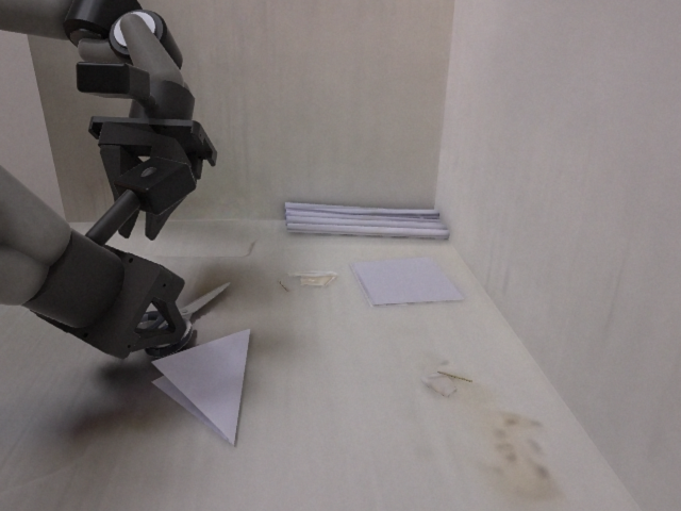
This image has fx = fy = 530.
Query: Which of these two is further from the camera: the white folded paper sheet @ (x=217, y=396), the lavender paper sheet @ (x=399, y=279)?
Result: the lavender paper sheet
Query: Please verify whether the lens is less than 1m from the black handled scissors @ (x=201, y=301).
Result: yes
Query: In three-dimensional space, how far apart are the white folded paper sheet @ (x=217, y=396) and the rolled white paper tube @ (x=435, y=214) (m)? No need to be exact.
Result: 0.43m
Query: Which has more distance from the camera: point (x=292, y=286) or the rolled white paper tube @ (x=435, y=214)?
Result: the rolled white paper tube @ (x=435, y=214)
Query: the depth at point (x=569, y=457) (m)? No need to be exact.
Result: 0.36m
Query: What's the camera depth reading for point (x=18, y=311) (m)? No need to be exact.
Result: 0.51m
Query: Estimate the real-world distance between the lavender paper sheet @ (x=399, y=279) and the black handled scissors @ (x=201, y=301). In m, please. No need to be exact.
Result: 0.21m
